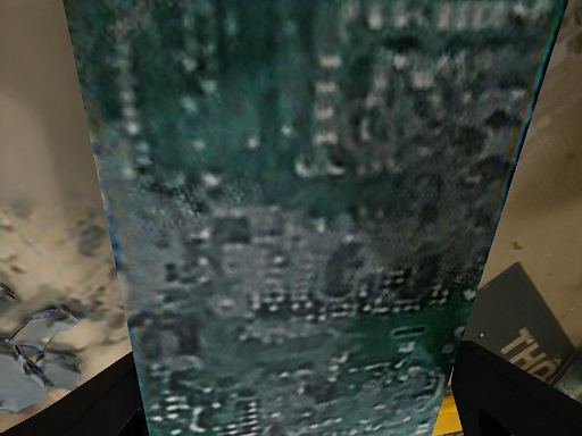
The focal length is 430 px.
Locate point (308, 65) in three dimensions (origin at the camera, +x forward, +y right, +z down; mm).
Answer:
(61, 2, -22)

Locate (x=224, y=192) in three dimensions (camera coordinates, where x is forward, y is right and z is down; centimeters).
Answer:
(6.7, -1.0, -0.4)

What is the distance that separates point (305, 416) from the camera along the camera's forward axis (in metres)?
0.099

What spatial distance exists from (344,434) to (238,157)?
0.078 meters

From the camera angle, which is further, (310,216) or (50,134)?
(50,134)

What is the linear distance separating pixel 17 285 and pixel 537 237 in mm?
184

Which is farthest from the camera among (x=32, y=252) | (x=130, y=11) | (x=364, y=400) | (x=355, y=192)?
(x=32, y=252)

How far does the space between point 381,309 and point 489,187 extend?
31 millimetres

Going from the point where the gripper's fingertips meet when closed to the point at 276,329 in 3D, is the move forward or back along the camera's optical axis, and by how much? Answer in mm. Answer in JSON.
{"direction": "back", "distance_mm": 19}

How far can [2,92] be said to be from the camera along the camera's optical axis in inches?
4.05

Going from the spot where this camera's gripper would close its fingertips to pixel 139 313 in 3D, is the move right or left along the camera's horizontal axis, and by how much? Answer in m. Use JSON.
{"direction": "left", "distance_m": 0.031}

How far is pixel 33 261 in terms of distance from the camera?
0.419ft

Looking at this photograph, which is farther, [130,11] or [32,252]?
[32,252]

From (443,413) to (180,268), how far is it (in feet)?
0.596

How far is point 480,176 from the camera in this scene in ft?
0.253

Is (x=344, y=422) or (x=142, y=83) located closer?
(x=142, y=83)

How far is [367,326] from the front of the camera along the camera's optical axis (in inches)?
3.52

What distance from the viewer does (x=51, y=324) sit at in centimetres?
13.7

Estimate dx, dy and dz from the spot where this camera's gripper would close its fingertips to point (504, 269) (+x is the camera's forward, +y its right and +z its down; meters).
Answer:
(0.072, 0.082, -0.013)

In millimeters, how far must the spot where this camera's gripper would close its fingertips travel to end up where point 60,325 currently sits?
86

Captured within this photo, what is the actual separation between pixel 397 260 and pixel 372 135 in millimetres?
27

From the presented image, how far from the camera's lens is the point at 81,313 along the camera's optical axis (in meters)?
0.141

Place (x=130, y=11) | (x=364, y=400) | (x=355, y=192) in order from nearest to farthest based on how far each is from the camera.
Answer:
(x=130, y=11), (x=355, y=192), (x=364, y=400)

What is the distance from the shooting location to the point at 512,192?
0.505ft

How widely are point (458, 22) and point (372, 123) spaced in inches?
0.73

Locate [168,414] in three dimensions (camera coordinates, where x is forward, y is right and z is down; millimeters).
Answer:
(89, -25, 41)

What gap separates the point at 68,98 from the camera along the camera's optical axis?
0.107 metres
